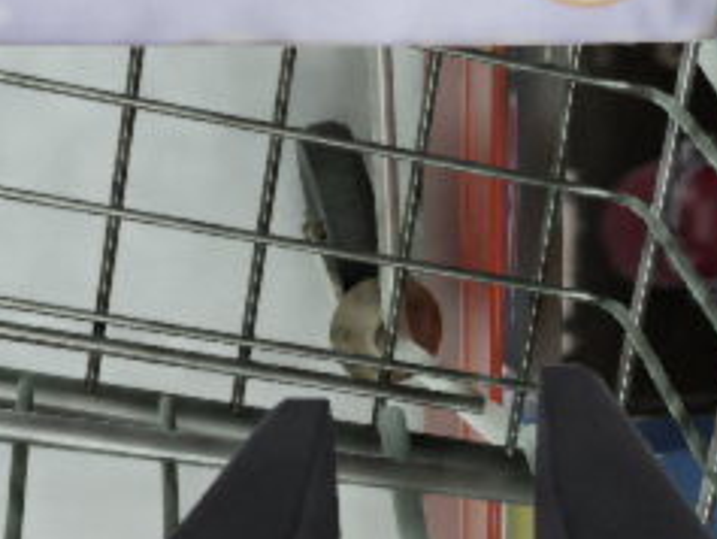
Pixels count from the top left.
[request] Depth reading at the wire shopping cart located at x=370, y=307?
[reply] Approx. 698 mm.
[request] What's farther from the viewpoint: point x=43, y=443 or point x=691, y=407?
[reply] Point x=691, y=407.
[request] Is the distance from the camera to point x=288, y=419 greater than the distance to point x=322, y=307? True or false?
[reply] False.
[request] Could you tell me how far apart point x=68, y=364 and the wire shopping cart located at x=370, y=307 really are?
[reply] Approx. 189 mm.
